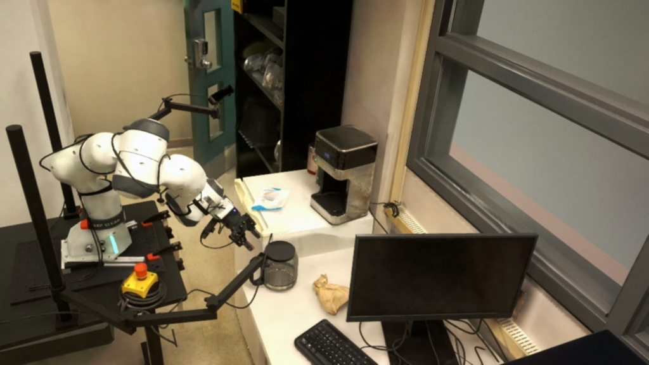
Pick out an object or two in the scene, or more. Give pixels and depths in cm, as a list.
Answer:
- brown crumpled paper bag [334, 299]: 182.5 cm
- yellow emergency stop box [149, 284]: 153.9 cm

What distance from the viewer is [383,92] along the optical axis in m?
2.047

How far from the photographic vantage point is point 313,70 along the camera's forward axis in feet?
7.378

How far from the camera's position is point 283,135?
7.738ft

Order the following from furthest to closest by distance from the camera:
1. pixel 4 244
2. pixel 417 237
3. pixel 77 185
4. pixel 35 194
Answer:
pixel 4 244 → pixel 77 185 → pixel 417 237 → pixel 35 194

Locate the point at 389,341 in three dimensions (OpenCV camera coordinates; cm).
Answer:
(22.7, 55.8, 172.0)

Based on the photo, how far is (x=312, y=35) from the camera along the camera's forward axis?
2.164m

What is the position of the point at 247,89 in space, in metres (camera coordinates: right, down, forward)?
(-0.489, -0.593, 3.120)

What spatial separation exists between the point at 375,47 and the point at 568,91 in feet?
2.927

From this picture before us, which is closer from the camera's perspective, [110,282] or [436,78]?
[110,282]

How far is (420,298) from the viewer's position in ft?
5.077

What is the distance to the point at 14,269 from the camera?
5.307 feet

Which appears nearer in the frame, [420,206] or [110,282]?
[110,282]

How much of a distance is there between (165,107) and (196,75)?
3.995ft

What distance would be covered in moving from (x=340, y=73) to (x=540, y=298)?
51.72 inches

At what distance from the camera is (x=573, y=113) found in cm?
132.7

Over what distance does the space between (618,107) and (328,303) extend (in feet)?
3.706

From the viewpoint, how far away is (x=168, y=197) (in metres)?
1.475
